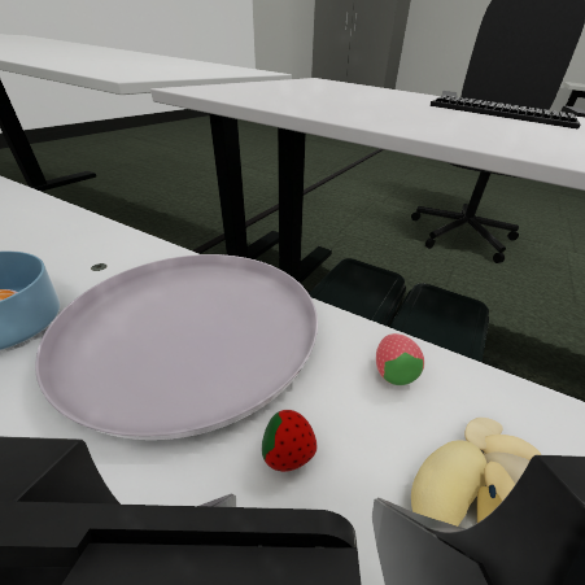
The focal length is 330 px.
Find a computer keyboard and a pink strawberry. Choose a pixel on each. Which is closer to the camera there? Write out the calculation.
Computer keyboard: pixel (525, 114), depth ≈ 81.7 cm
Pink strawberry: pixel (392, 354), depth ≈ 30.8 cm
Comparison: 30.8 < 81.7
Closer: pink strawberry
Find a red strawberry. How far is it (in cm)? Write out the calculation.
Position in the image: (288, 426)
Edges: (289, 410), (289, 470)
Size in the image = 470 - 410 = 60 px
Actual size ≈ 4.2 cm
Distance = focal length × actual size / size in the image = 330 × 4.2 / 60 = 23.1 cm
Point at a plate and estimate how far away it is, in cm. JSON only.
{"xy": [144, 354], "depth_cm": 33.2}
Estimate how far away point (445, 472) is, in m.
0.23
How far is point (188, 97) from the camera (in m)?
0.69
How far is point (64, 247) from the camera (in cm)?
47.9
